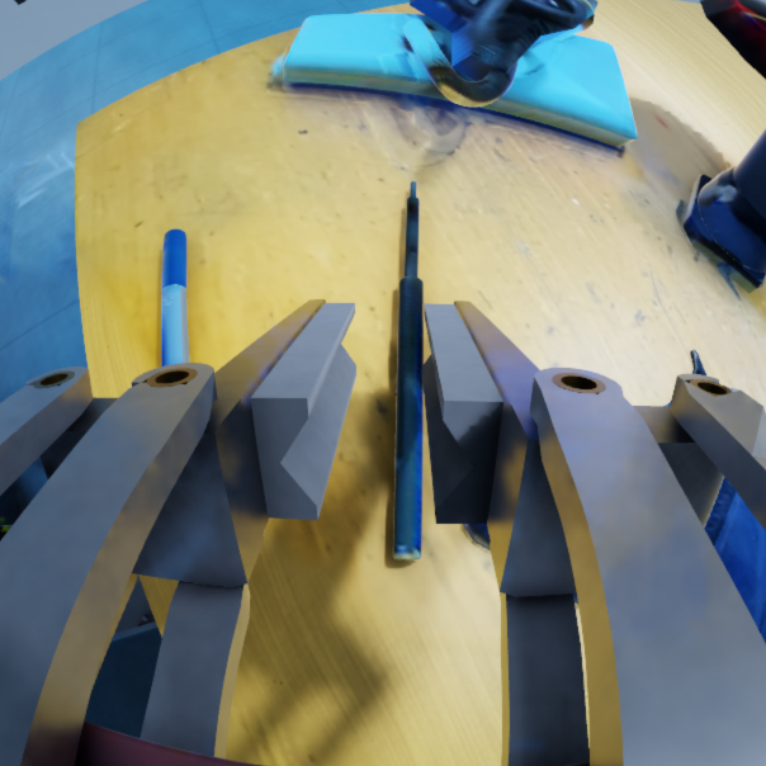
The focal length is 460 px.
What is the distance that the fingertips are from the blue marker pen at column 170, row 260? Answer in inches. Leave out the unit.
3.8
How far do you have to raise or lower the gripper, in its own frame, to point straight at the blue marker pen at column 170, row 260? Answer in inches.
up: 0.8
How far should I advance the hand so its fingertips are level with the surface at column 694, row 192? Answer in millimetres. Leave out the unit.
84
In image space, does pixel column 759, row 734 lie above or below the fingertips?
Below.
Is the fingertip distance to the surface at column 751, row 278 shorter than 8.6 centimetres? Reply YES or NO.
NO.
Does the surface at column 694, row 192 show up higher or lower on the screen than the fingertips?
Higher.
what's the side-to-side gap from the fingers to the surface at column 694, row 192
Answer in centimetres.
right: 13.8
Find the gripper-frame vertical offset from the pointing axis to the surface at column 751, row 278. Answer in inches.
up: 0.8
